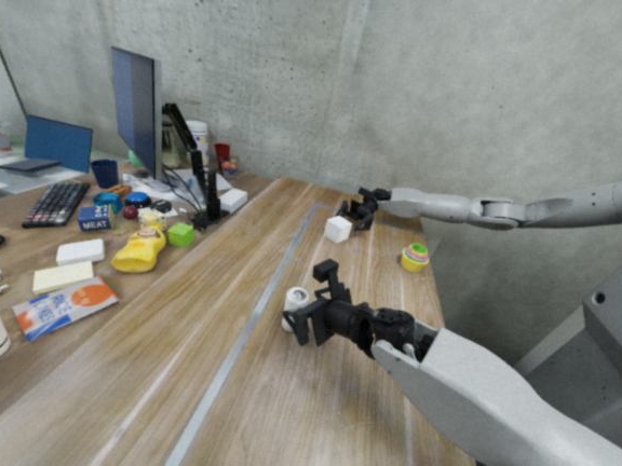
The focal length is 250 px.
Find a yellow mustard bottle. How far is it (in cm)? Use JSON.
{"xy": [137, 244], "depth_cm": 71.2}
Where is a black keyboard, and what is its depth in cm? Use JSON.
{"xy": [43, 216], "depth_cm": 79.2}
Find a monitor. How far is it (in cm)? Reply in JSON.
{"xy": [135, 84], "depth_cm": 91.4}
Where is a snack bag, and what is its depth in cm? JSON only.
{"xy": [78, 306], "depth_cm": 56.5}
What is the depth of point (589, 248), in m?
1.142
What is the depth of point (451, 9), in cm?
89.2
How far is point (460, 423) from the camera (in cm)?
29.3
